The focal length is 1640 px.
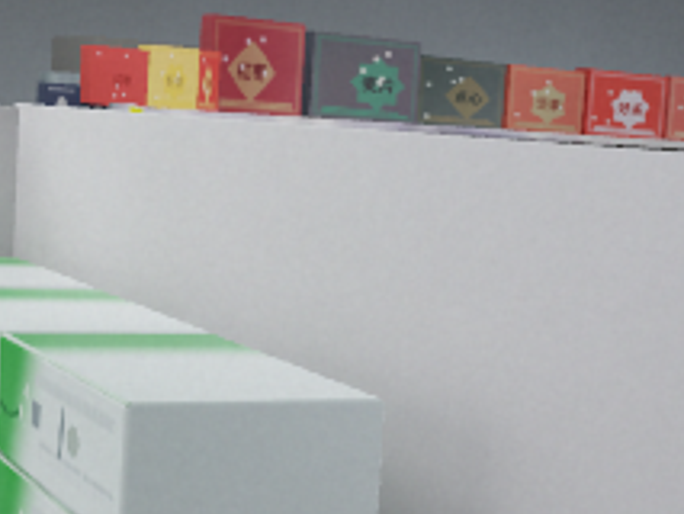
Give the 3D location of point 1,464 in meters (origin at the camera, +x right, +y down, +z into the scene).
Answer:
(-0.348, 0.213, 1.699)

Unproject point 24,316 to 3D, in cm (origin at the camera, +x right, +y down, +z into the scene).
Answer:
(-35.4, 6.8, 185.8)

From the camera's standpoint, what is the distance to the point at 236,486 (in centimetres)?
138.7

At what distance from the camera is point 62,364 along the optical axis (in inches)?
59.94

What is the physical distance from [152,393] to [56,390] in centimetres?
16.5

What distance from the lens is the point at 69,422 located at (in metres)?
1.483

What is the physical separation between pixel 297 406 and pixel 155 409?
12.6cm

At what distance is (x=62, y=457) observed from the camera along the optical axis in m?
1.500

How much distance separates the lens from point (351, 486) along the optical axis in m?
1.434

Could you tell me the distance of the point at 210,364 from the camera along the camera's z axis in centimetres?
158.1

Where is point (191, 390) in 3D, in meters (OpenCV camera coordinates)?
(-0.130, 0.116, 1.423)

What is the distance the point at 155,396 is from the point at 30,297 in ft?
2.343

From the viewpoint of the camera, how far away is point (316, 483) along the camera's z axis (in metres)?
1.419

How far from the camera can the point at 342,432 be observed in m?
1.425

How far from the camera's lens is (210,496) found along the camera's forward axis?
4.522 feet
